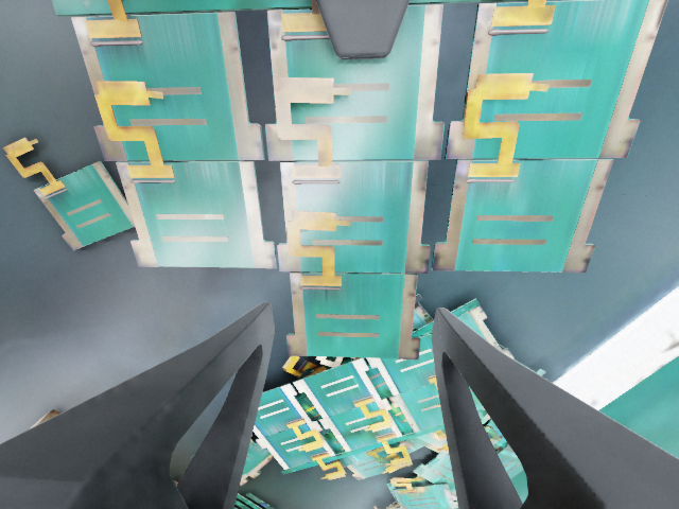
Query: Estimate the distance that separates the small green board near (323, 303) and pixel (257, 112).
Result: Around 0.109 m
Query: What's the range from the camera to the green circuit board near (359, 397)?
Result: Around 0.226 m
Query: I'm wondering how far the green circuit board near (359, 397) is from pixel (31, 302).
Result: Around 0.233 m
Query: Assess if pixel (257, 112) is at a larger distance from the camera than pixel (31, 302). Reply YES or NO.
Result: NO
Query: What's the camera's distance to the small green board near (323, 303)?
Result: Around 0.123 m
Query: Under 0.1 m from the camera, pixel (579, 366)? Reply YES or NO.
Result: NO
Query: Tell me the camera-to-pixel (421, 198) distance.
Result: Around 0.104 m
